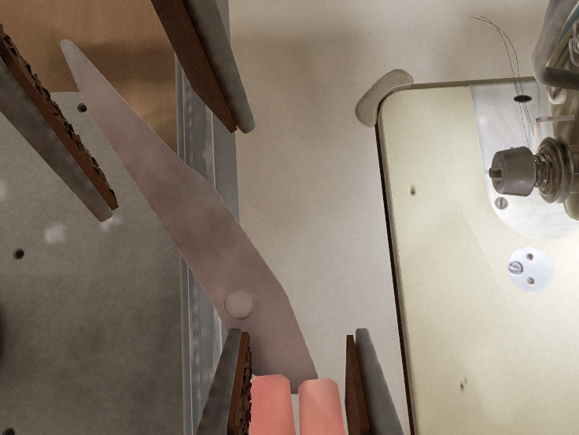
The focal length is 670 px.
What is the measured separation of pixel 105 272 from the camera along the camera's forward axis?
2.380 ft

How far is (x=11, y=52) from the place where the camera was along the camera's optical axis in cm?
13.6

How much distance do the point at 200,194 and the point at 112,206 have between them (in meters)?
0.061

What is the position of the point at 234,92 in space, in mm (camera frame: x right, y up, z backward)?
(-13, 31, -163)

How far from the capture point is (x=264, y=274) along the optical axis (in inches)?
8.54

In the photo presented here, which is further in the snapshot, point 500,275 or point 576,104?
point 500,275

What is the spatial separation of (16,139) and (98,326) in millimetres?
242

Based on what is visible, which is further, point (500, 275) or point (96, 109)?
point (500, 275)

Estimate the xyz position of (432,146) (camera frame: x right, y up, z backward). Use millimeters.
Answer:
(82, 40, -380)

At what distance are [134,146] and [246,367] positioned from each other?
0.091 meters

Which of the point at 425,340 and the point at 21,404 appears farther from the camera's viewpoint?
the point at 21,404

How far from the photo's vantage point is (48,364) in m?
0.698

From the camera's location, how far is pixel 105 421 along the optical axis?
2.234 feet

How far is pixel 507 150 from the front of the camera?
9.64 inches

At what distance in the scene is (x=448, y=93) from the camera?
390 millimetres

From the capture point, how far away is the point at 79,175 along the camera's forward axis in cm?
15.4

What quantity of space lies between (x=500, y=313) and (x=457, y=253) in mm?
39

